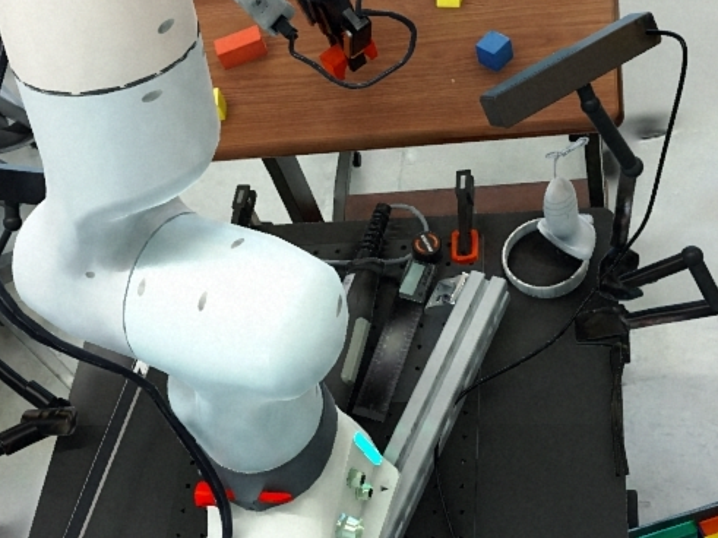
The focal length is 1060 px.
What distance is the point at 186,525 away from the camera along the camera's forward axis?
1052 millimetres

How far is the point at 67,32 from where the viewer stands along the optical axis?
1.801 feet

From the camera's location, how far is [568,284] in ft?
3.568

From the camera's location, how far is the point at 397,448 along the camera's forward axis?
1.001m

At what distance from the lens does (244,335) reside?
0.658 metres

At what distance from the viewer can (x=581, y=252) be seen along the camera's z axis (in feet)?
3.565

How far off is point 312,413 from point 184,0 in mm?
385

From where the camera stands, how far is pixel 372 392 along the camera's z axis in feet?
3.536

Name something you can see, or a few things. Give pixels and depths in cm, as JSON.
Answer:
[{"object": "red block", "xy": [240, 47], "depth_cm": 133.1}, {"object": "hand controller", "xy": [559, 212], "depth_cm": 104.8}]

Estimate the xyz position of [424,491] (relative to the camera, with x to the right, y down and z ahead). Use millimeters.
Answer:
(63, 212, 1013)

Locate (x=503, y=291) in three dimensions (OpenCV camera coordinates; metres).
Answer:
(0.147, 0.023, 1.078)

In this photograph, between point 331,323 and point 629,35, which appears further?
point 629,35

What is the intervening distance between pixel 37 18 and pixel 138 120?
0.077m

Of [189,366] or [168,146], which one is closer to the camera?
[168,146]

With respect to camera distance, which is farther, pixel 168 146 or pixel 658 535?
pixel 658 535

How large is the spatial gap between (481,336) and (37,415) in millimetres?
473

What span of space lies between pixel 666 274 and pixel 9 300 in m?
0.629

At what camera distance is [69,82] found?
22.32 inches
